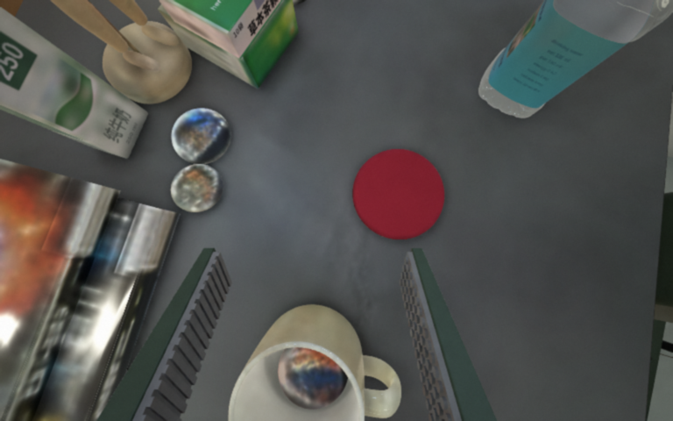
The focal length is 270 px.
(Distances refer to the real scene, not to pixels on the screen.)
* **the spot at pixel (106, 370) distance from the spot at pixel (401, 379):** 247 mm
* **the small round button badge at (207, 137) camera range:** 269 mm
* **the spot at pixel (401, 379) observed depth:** 240 mm
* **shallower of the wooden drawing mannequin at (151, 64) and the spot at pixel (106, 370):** The spot at pixel (106, 370)
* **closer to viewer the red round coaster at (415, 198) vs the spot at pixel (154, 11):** The red round coaster at (415, 198)
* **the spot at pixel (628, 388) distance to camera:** 235 mm
